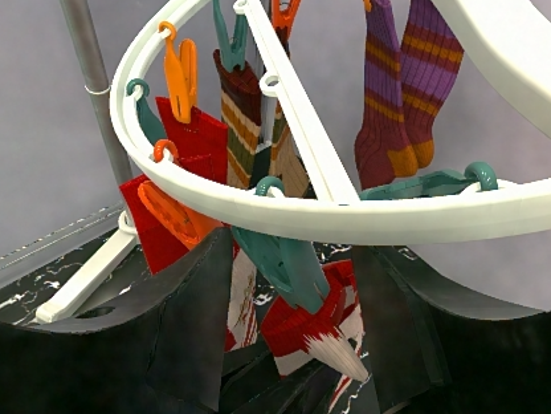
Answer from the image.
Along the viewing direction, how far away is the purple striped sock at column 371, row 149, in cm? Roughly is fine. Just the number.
49
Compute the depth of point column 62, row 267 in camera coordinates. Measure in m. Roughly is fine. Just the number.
0.57
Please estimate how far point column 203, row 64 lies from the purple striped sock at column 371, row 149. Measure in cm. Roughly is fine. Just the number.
31
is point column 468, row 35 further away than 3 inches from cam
Yes.
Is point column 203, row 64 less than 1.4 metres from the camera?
Yes.
